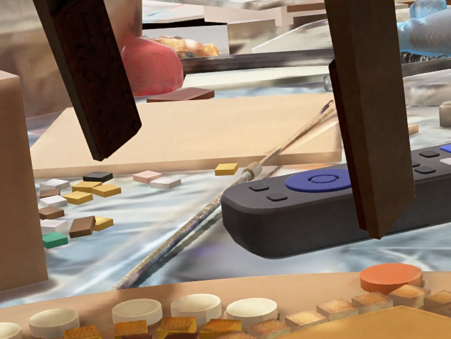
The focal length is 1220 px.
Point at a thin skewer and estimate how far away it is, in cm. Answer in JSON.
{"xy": [132, 275], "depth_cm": 41.7}
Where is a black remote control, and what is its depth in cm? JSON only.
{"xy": [314, 210], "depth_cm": 42.0}
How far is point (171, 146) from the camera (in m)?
0.59
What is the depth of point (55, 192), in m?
0.54
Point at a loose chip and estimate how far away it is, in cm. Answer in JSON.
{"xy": [137, 178], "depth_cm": 55.2}
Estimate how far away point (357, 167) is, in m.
0.32
